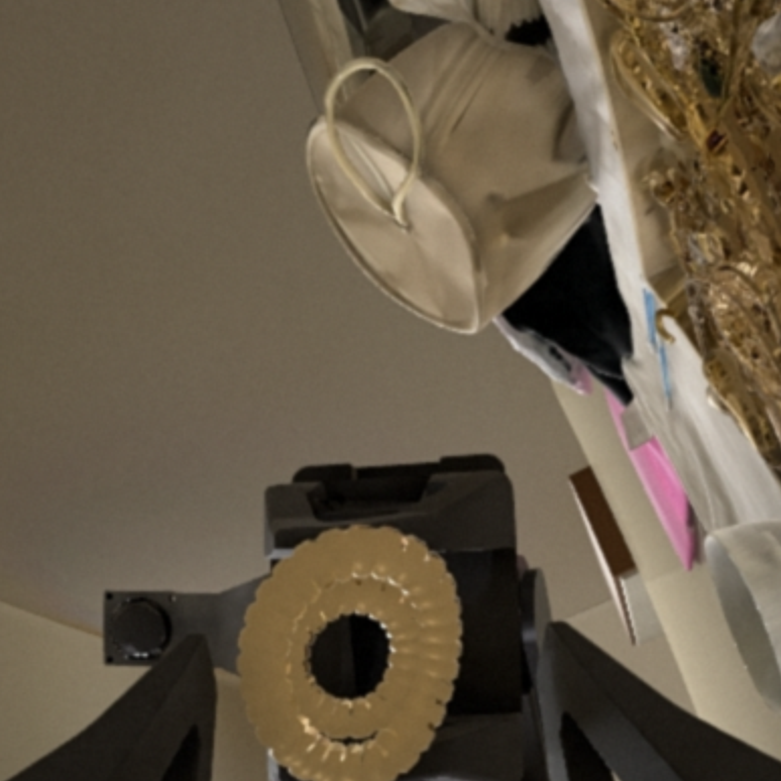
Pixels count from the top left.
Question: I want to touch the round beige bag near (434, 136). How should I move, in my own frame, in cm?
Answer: Right 3.8 cm; up 7.2 cm; forward 25.5 cm

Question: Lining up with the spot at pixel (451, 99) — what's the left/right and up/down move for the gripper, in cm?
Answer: Right 4.6 cm; up 9.0 cm

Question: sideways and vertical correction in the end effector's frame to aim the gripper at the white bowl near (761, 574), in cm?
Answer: Right 14.6 cm; down 6.1 cm

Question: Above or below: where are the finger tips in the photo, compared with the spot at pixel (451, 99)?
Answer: Below

